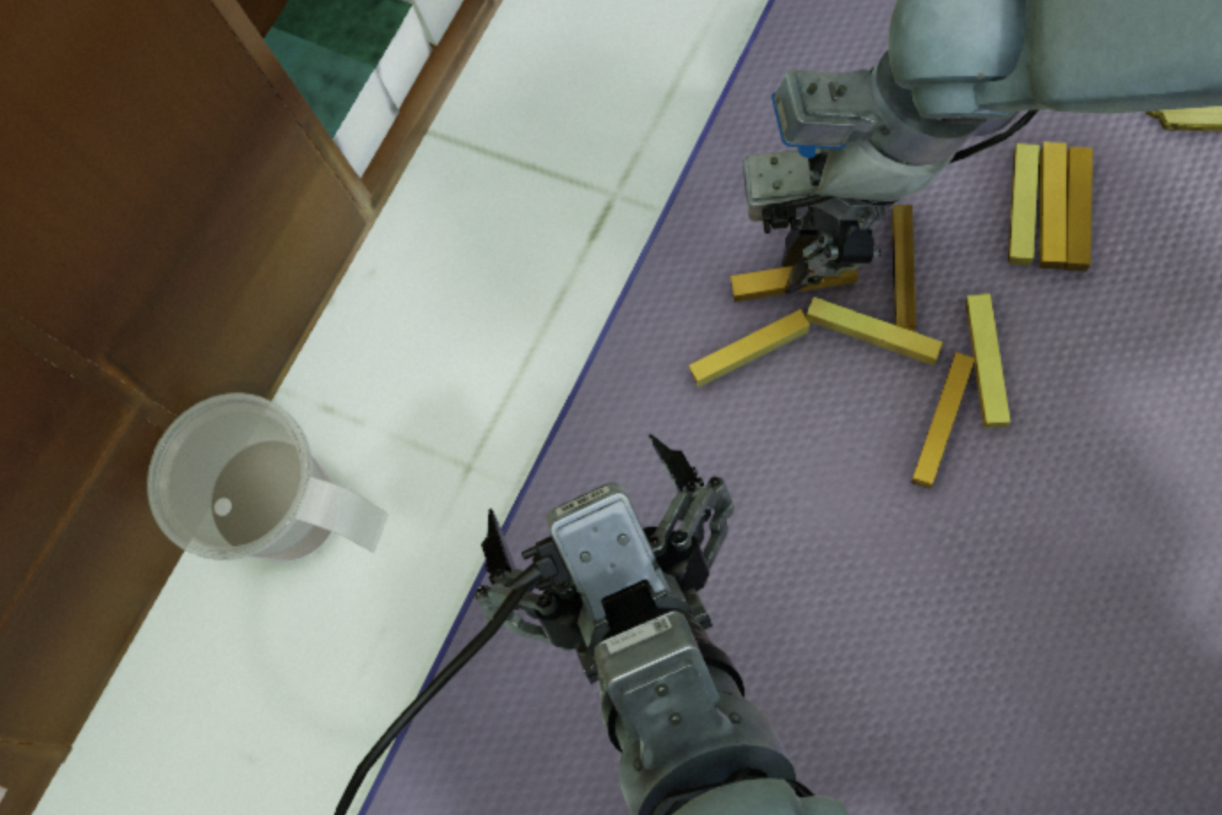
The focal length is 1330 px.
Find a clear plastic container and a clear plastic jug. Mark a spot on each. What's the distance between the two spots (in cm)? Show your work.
Clear plastic container: pixel (213, 453), depth: about 96.9 cm
Clear plastic jug: pixel (340, 506), depth: about 94.5 cm
Gap across the image: about 10.3 cm
Depth gap = 96.9 - 94.5 = 2.4 cm
Total distance = sqrt(gap across the image^2 + depth gap^2) = sqrt(10.3^2 + 2.4^2) = 10.6 cm
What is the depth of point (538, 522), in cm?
103.7
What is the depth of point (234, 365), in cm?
103.1
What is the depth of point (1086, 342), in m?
1.013
